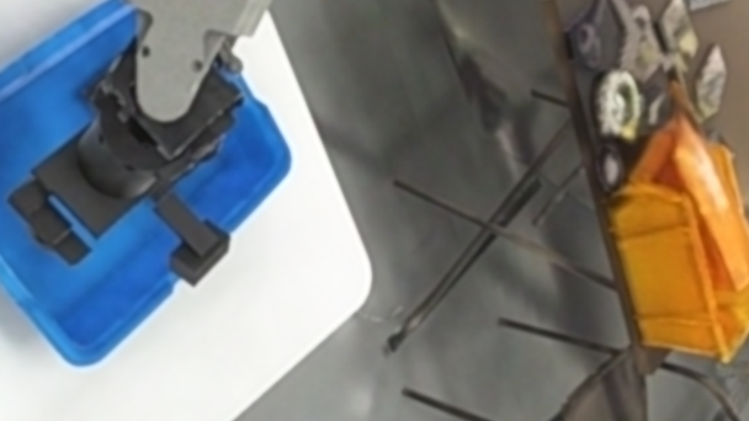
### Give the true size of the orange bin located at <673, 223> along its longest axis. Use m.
0.44m

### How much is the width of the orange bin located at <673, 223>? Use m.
0.21m

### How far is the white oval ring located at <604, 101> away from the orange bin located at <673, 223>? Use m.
0.23m

